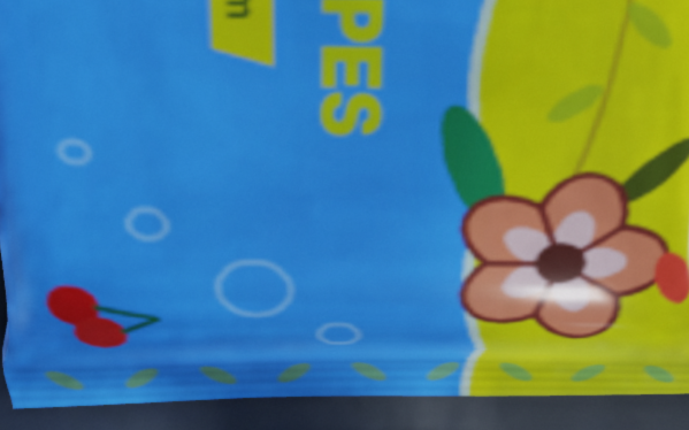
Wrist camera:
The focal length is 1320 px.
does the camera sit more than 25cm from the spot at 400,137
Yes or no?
No
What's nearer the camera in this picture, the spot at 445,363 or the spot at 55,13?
The spot at 55,13
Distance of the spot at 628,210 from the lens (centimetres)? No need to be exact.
15cm
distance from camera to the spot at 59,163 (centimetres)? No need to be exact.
14cm
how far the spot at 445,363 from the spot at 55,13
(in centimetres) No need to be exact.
7cm
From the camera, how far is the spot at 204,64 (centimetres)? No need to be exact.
14cm
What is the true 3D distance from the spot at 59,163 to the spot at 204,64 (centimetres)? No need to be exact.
2cm
